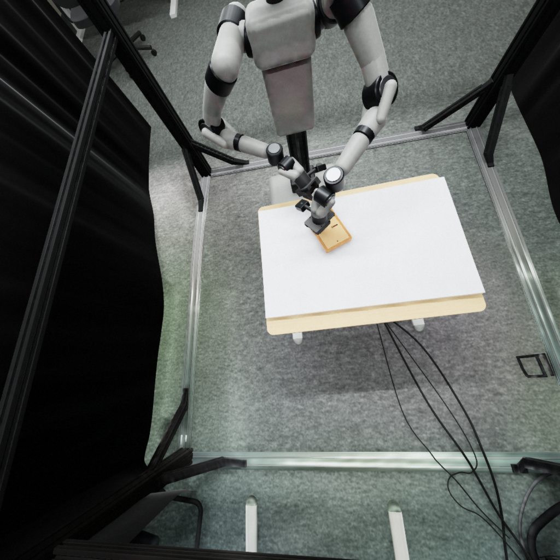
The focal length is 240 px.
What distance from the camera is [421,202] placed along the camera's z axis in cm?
98.7

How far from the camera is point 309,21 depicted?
2.220 feet

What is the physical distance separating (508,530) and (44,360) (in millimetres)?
2152

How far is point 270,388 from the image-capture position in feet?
4.807

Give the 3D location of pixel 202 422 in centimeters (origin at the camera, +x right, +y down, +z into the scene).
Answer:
(-47.9, 87.5, 148.2)

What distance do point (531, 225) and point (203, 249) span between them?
2.142 metres

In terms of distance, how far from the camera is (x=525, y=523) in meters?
1.104

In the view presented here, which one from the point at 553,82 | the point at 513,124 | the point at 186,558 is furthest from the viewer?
the point at 513,124

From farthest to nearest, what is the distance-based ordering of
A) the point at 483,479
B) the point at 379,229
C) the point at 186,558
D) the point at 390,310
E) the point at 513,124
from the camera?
the point at 513,124 > the point at 483,479 > the point at 379,229 > the point at 390,310 > the point at 186,558

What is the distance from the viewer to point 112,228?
4.744ft

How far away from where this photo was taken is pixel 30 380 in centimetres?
69.3

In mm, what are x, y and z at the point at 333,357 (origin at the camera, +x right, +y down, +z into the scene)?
(324, 468, 1450)

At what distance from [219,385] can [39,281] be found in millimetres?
1079

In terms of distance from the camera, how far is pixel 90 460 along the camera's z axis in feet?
3.532

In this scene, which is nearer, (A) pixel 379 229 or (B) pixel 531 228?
(A) pixel 379 229

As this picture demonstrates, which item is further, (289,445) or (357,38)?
(289,445)

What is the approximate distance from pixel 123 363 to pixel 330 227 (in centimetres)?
127.6

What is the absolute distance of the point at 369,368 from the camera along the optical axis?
139.9cm

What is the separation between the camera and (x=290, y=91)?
2.872 feet

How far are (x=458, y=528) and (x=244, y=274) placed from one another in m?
1.729

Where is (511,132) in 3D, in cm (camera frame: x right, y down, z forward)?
(158.7, -101.0, 165.3)

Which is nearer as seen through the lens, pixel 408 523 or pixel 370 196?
pixel 370 196

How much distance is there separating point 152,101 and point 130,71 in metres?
0.156
